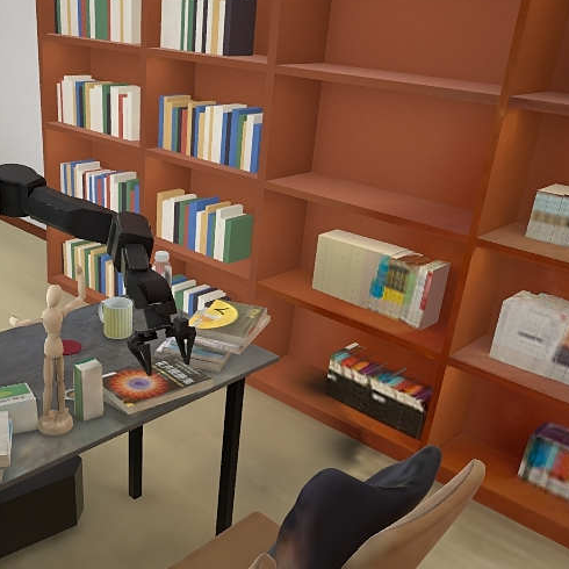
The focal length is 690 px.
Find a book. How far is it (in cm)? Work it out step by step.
Pixel: (122, 383)
Edge pixels: (107, 397), (199, 370)
Size in pixels = sqrt((199 - 107)^2 + (397 - 370)^2) = 96 px
Real size ≈ 23.9 cm
Depth = focal length * real size / size in pixels = 690 * 23.9 / 96 = 171.8 cm
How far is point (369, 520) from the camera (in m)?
1.197
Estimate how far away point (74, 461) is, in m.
2.246
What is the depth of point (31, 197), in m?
1.818
